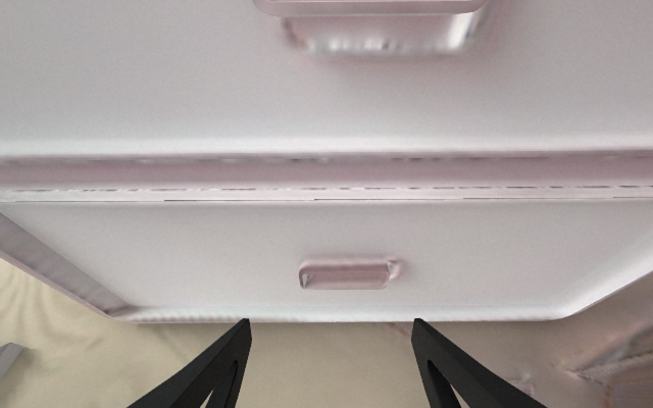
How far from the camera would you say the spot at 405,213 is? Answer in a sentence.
The spot at 405,213 sits 0.091 metres from the camera.
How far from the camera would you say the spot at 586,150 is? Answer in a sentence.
The spot at 586,150 sits 0.062 metres from the camera.
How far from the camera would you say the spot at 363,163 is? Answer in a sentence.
The spot at 363,163 sits 0.067 metres from the camera.
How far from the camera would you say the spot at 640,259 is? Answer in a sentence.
The spot at 640,259 sits 0.106 metres from the camera.
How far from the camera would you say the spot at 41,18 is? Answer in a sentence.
The spot at 41,18 sits 0.049 metres from the camera.
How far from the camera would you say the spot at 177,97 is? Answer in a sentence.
The spot at 177,97 sits 0.061 metres from the camera.
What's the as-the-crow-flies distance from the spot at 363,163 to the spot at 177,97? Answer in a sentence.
Measured in 3D, the distance from the spot at 363,163 to the spot at 177,97 is 0.060 metres.
